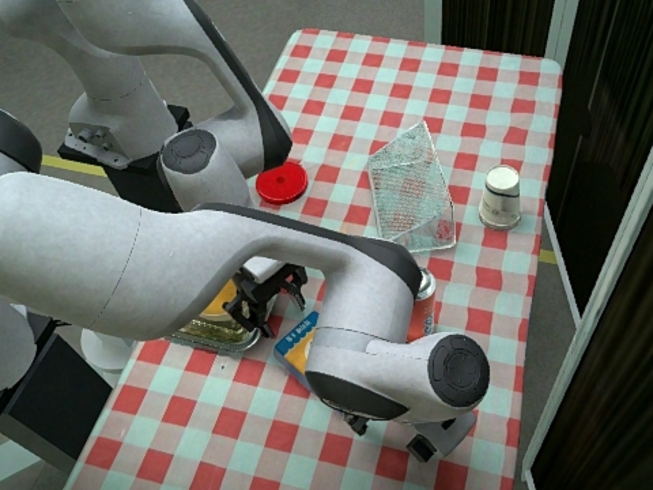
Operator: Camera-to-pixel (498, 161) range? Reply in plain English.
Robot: Its depth is about 46.5 inches.
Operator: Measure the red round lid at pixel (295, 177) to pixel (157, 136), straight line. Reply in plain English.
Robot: I'd say 11.2 inches.
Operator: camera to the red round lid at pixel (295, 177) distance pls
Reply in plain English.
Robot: Roughly 47.2 inches from the viewpoint.
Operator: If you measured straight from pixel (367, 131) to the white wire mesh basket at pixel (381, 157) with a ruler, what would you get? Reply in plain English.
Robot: Around 5.3 inches.
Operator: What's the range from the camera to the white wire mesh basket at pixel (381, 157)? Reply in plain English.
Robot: Roughly 45.3 inches.
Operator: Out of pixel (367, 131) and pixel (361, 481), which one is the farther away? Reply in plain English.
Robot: Pixel (367, 131) is deeper.
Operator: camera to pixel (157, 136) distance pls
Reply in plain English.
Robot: Its depth is about 49.5 inches.
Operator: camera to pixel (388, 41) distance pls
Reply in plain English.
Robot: Pixel (388, 41) sits about 55.7 inches away.
